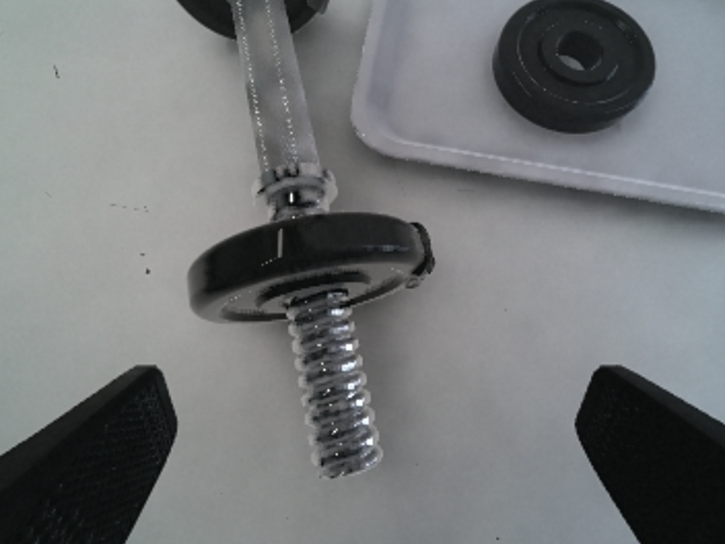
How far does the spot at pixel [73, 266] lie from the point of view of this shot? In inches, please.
7.6 in
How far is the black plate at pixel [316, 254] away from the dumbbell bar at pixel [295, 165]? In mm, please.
57 mm
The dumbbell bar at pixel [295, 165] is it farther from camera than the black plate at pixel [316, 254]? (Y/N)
Y
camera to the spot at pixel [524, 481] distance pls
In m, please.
0.173 m
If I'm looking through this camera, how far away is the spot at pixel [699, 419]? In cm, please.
6.3 cm
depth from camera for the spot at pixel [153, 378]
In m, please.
0.076 m
